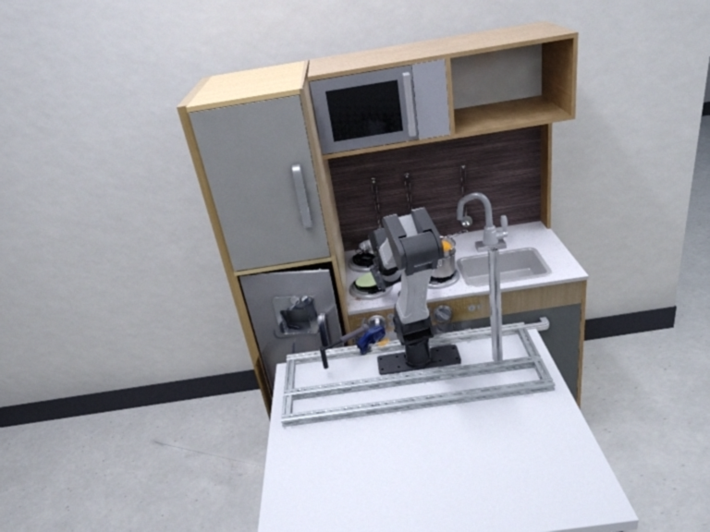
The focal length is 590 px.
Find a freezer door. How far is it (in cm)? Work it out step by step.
Pixel: (268, 172)
Edge pixels: (244, 103), (275, 264)
Apparent size = sqrt((275 - 244)^2 + (264 - 103)^2) = 164 px
Real size ≈ 42.4 cm
Depth = focal length * real size / apparent size = 590 * 42.4 / 164 = 152.5 cm
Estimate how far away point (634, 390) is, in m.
2.038
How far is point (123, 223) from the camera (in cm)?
197.6
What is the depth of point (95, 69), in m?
1.734
